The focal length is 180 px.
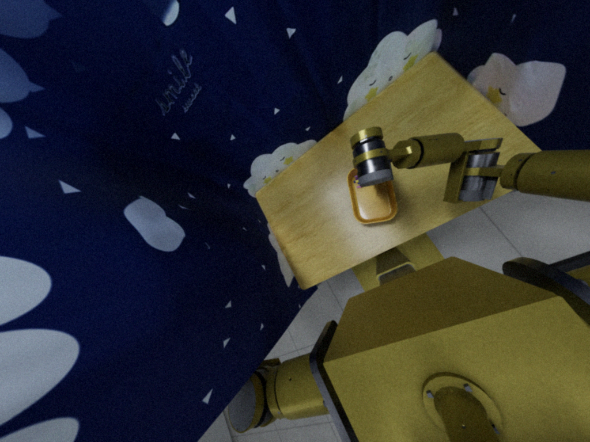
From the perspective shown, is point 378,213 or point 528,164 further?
point 378,213

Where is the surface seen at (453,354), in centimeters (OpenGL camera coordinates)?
(19.5, -16.5, -21.7)

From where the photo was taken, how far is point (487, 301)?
22.8 cm

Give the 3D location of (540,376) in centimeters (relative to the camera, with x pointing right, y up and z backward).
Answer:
(26.0, -16.5, -18.7)

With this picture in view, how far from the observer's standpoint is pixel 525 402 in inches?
7.50

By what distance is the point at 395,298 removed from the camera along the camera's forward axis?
377 millimetres

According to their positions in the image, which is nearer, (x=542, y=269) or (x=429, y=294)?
(x=542, y=269)

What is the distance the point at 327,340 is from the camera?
0.38 m

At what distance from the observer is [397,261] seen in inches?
28.55

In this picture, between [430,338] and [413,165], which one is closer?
[430,338]

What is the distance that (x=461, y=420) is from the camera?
0.585ft

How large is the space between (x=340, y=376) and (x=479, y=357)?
17.8 centimetres

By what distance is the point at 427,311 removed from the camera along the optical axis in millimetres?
275

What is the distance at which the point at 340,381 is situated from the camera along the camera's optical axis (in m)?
0.27

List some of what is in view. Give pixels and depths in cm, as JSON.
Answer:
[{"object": "yellow plastic tray", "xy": [366, 204], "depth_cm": 77.1}]

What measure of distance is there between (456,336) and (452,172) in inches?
15.69

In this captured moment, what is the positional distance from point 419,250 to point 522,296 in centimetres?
99.2

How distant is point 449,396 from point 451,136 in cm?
44.6
